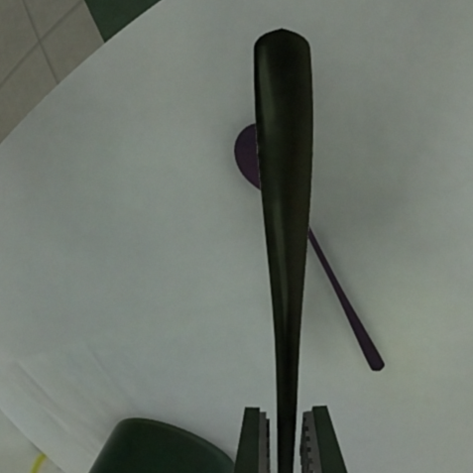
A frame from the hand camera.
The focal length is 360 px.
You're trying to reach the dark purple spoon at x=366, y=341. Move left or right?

right

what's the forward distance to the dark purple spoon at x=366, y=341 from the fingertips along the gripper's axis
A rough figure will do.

about 13 cm

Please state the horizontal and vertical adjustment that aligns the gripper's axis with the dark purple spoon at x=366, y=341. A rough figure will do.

right: 6 cm; down: 5 cm

